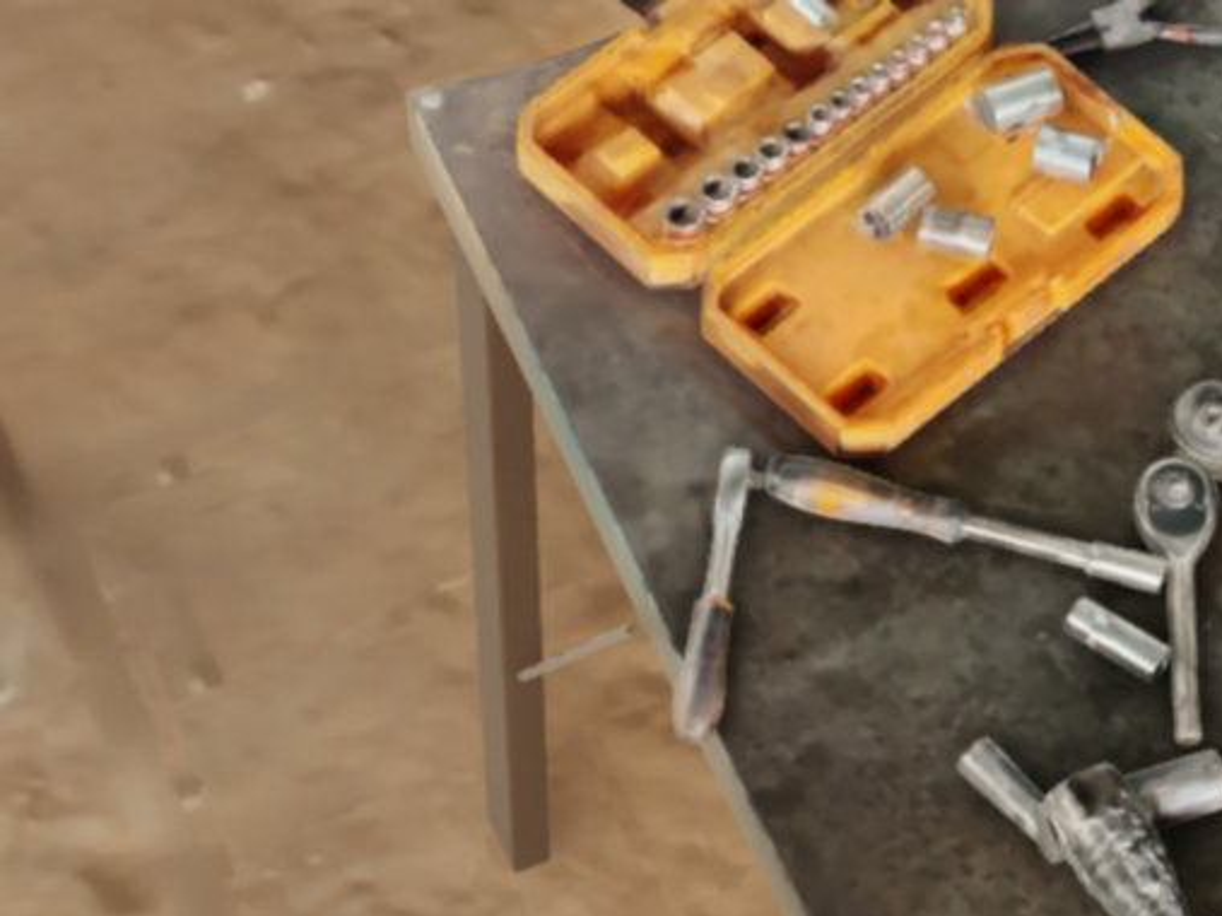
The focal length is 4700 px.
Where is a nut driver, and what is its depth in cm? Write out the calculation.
Position in the image: (955, 519)
Endpoints: (764, 472), (1164, 572)
Apparent size = sqrt((1164 - 764)^2 + (572 - 472)^2) = 412 px
Real size ≈ 20.1 cm
Depth = focal length * real size / apparent size = 4700 * 20.1 / 412 = 229.3 cm
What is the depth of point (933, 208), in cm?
235.5
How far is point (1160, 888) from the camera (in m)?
2.160
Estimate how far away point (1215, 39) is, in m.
2.447
